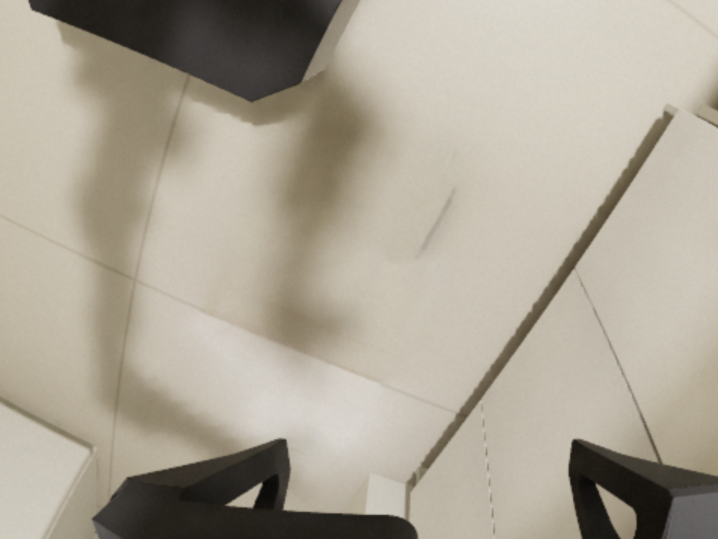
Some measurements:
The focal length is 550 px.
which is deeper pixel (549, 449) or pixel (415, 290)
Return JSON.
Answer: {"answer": "pixel (415, 290)"}
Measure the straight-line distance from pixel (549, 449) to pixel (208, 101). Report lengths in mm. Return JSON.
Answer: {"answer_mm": 962}
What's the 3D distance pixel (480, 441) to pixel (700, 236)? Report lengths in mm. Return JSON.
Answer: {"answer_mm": 677}
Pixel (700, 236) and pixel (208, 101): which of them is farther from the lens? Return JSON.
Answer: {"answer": "pixel (208, 101)"}
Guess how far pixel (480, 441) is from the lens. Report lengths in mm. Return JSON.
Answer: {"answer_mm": 1149}
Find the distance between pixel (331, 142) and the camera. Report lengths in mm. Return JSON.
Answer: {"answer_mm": 1116}
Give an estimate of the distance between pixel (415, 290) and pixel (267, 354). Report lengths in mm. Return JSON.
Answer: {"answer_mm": 427}
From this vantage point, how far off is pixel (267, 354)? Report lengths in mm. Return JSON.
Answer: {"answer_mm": 1389}
